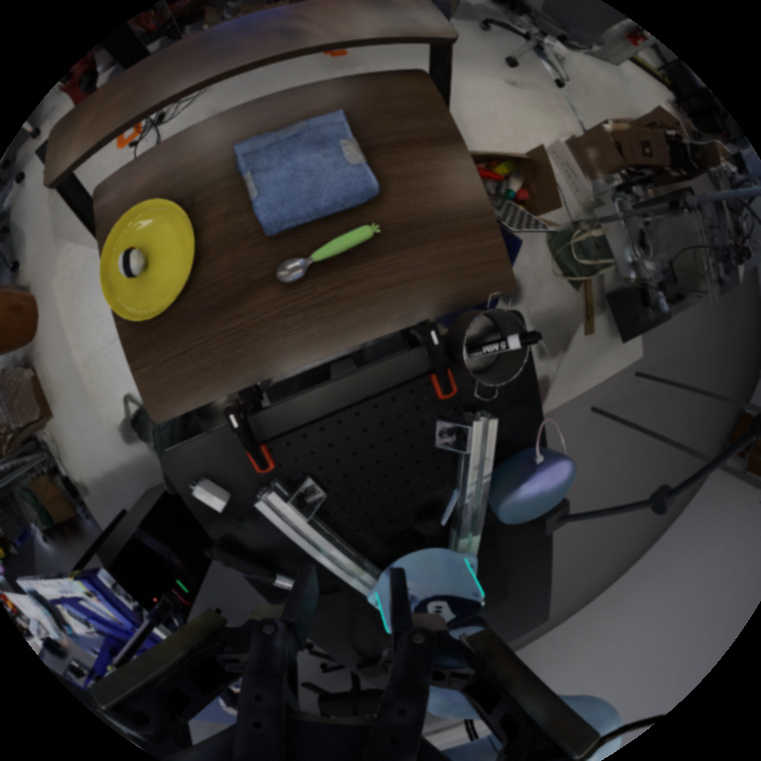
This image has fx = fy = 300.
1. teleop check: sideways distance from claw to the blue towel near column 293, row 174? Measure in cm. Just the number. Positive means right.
-10.4
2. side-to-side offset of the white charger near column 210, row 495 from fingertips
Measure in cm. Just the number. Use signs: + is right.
-23.1
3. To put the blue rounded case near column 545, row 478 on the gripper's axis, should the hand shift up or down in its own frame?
down
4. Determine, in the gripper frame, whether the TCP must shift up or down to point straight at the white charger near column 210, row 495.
down
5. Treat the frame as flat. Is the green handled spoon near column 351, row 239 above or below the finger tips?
above
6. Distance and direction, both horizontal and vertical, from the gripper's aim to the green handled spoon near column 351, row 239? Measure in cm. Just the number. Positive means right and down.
[-2.6, -24.8]
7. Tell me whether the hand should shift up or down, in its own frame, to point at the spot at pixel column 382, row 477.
down
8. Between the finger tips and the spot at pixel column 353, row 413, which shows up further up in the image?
the spot at pixel column 353, row 413
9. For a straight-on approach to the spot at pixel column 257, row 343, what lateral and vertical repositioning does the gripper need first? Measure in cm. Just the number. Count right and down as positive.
[-15.9, -11.3]
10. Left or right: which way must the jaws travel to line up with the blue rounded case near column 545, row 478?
right
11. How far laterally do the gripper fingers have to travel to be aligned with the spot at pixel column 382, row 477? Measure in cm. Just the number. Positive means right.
+1.6
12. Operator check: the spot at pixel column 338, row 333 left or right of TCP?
left
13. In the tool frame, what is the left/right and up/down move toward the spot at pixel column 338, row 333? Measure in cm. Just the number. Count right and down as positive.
[-4.6, -12.4]
